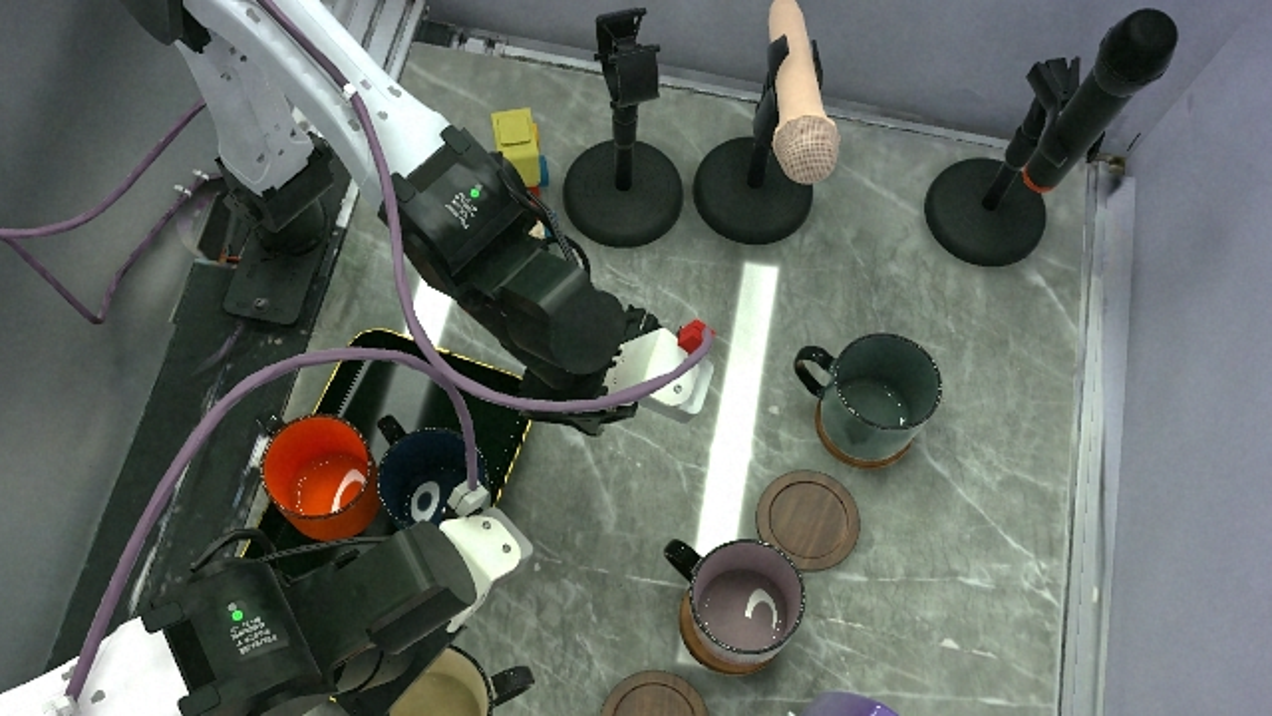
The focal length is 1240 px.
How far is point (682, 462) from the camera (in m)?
1.11
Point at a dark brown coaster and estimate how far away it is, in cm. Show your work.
Pixel: (823, 532)
Endpoints: (768, 485), (850, 550)
Span in the image = sqrt((850 - 768)**2 + (550 - 485)**2) = 105 px
True span ~ 9.1 cm
Distance = focal length * true span / span in the image = 1240 * 9.1 / 105 = 107.5 cm
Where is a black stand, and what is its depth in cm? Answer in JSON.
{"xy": [636, 185], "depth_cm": 120.1}
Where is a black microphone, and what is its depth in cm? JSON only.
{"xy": [1100, 98], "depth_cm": 92.0}
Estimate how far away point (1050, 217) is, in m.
1.23
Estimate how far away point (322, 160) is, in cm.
104.7
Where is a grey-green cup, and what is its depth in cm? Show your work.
Pixel: (863, 386)
Endpoints: (821, 414), (931, 359)
Span in the image = sqrt((931 - 821)**2 + (414 - 359)**2) = 123 px
True span ~ 10.8 cm
Distance = focal length * true span / span in the image = 1240 * 10.8 / 123 = 108.9 cm
